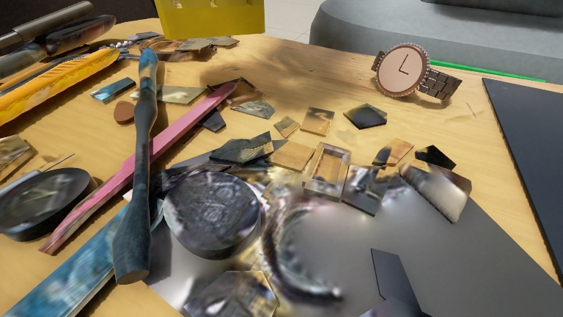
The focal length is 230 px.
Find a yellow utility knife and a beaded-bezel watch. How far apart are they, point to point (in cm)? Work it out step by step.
Yellow utility knife: at (33, 89), depth ≈ 15.0 cm
Beaded-bezel watch: at (392, 80), depth ≈ 18.1 cm
Gap across the image ≈ 25.2 cm
Depth gap = 18.1 − 15.0 = 3.1 cm
Distance = √(gap across the image² + depth gap²) = √(25.2² + 3.1²) = 25.4 cm
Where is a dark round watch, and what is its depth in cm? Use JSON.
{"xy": [65, 191], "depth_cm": 10.2}
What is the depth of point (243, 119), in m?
0.159
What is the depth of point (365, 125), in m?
0.155
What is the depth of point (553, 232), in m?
0.101
